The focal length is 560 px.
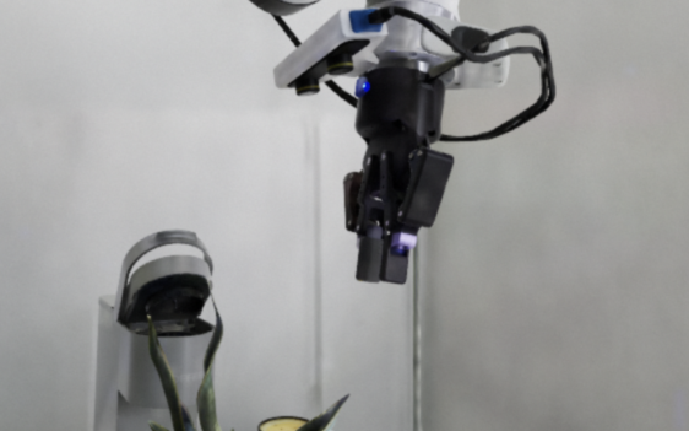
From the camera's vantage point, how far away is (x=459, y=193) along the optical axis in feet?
4.64

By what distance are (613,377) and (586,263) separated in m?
0.21

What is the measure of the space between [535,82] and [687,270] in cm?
49.5

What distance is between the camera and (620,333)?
3.383ft

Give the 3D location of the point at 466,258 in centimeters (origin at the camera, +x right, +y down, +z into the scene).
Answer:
(29.9, 10.5, 138.4)

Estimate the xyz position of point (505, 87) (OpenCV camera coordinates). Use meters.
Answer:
(0.369, -0.292, 1.288)

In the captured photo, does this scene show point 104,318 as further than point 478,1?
No

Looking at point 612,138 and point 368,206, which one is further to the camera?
point 612,138

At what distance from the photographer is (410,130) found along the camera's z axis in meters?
0.45

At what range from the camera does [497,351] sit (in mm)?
1289

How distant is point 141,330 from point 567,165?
85.7cm

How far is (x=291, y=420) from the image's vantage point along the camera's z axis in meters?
0.91

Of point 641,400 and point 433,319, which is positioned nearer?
point 641,400

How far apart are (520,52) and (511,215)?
2.953 ft

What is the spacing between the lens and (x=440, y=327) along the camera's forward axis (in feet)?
4.79

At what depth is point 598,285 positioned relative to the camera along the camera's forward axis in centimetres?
107.2

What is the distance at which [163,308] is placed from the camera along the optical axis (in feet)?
2.38

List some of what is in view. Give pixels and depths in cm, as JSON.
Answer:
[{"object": "green plant", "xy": [183, 419], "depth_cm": 56.4}]
